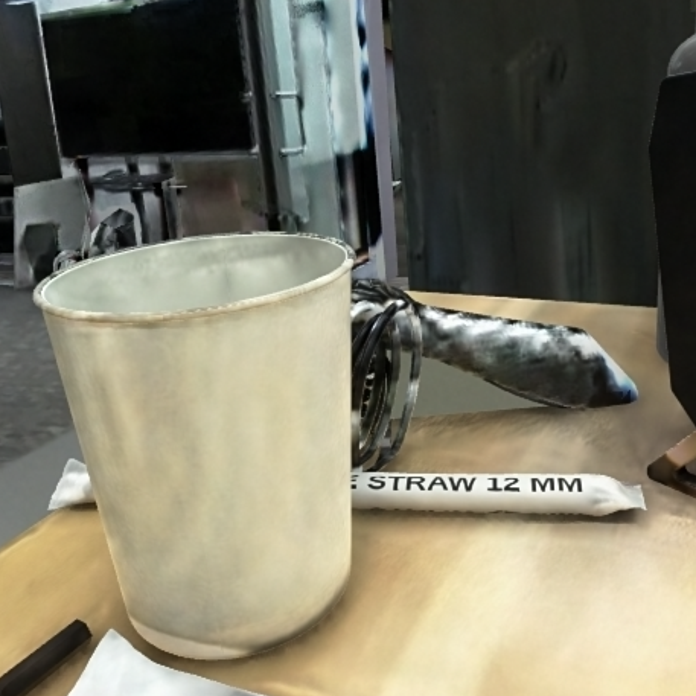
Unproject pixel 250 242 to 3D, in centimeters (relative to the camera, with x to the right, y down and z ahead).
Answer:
(-3.8, -4.1, 29.1)

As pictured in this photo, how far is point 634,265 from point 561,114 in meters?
0.167

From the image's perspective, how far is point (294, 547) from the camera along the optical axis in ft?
0.797

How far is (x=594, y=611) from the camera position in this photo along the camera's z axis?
259 mm

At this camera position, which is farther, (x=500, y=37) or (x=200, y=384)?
(x=500, y=37)

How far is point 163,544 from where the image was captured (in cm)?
23.4

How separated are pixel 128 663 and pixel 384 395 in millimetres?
179

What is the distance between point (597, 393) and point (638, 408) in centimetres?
2.3

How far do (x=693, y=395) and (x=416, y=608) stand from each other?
133 mm

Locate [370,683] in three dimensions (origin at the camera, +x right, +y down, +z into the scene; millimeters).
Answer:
(7, 98, 240)

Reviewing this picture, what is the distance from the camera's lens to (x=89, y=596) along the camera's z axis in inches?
11.37

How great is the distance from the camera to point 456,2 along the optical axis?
72.3 cm

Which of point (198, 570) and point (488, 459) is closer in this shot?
point (198, 570)

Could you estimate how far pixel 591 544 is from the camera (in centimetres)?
29.1

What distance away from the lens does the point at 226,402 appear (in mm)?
214

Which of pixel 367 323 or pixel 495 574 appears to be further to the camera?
pixel 367 323

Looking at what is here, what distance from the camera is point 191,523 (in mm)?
229
